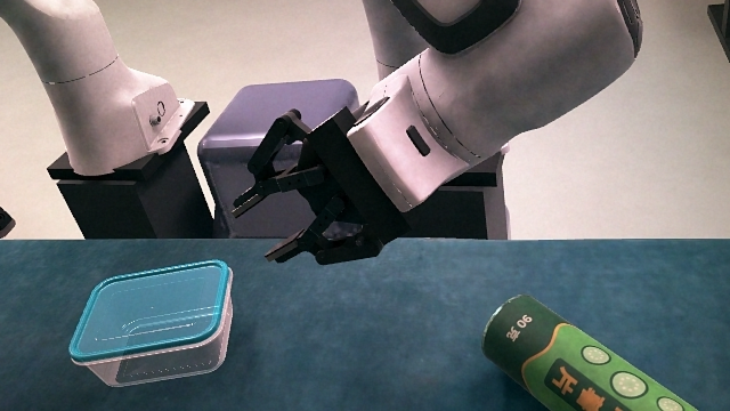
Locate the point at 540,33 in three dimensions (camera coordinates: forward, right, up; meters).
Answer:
(0.407, 0.104, 0.102)

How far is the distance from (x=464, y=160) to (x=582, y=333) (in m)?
0.175

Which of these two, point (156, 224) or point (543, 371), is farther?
point (156, 224)

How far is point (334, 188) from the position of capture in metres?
0.537

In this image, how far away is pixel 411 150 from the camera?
0.437 m

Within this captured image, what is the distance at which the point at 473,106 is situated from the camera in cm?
44.0

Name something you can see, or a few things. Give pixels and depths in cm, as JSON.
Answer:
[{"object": "clear plastic container", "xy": [156, 360], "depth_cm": 62.2}, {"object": "teal lid", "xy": [156, 325], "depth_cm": 63.0}]

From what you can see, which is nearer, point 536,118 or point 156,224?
point 536,118

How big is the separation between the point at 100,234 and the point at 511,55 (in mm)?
834

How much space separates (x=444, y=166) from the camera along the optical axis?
0.453 m

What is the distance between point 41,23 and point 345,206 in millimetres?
576

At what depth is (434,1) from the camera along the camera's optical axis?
16.40 inches

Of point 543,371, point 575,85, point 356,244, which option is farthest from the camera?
point 356,244

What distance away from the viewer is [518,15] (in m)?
0.412

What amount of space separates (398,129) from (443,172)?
4.3cm

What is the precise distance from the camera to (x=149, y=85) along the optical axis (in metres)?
1.030

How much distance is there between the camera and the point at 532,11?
40.8 centimetres

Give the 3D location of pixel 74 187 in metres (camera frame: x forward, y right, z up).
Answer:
(1.021, -0.432, 0.026)
